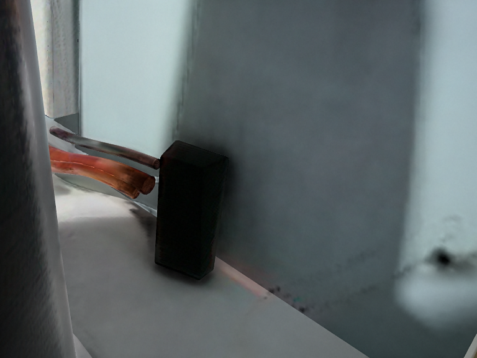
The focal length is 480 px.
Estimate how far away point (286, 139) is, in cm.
16.6
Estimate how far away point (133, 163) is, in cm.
22.2
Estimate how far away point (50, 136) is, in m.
0.26
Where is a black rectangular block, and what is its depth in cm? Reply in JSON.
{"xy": [189, 208], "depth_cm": 17.8}
